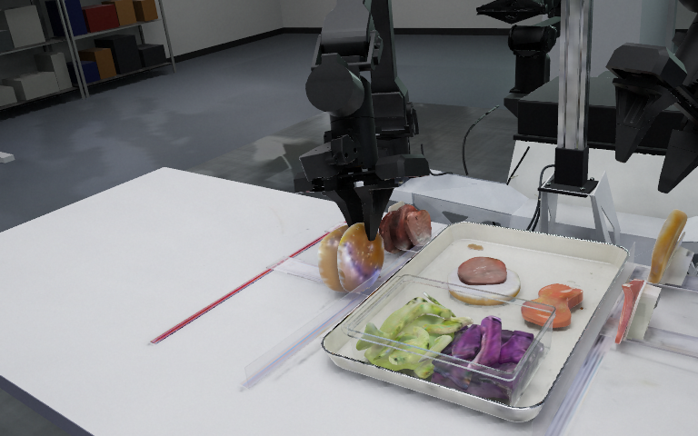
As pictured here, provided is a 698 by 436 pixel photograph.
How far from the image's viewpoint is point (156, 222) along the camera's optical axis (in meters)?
1.198

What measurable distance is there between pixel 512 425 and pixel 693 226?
0.598 metres

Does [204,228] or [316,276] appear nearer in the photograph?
[316,276]

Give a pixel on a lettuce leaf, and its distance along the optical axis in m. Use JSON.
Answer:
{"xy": [405, 312], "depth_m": 0.778}

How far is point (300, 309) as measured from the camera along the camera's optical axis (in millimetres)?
878

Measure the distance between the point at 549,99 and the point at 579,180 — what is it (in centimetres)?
22.8

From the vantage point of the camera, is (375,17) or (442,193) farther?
(442,193)

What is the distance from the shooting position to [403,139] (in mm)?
1162

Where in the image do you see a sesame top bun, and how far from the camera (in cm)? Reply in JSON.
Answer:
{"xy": [359, 253], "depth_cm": 85.6}

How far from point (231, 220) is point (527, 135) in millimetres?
559

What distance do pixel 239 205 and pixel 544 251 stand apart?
0.558 m

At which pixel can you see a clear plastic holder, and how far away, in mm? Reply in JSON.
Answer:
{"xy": [578, 354], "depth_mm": 695}

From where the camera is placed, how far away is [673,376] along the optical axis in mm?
683

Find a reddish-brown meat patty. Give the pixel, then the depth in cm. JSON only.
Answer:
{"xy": [478, 265], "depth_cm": 88.2}

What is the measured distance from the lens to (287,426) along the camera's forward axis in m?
0.674

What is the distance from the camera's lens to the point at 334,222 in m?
1.119

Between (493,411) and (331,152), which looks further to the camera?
(331,152)

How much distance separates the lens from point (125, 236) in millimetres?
1156

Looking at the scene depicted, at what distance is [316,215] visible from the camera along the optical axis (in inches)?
45.46

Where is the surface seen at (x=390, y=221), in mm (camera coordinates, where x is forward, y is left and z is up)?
(977, -60, -5)

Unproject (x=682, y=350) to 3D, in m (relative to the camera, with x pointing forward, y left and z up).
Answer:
(0.713, -0.350, -0.139)
